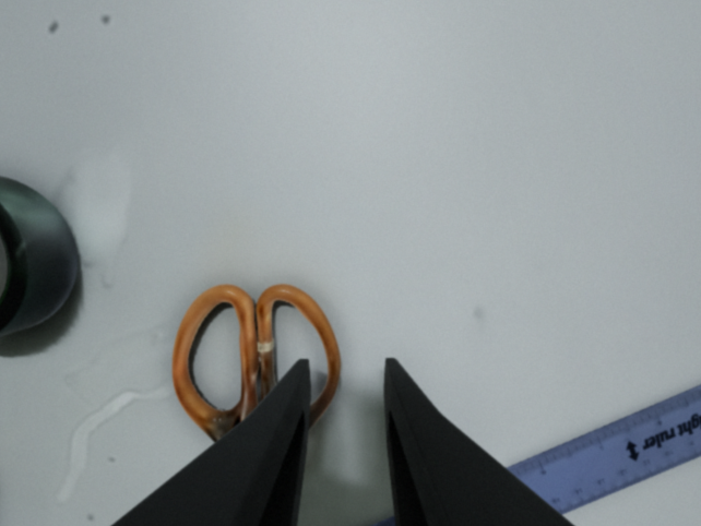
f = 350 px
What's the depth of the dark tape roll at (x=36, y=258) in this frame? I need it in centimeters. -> Roughly 11.6 cm
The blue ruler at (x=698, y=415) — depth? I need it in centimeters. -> Roughly 13.5 cm
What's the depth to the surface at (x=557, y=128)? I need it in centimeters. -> Roughly 12.6 cm
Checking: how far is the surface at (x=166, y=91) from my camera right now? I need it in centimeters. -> Roughly 12.7 cm
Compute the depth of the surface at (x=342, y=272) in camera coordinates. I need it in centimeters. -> Roughly 13.3 cm
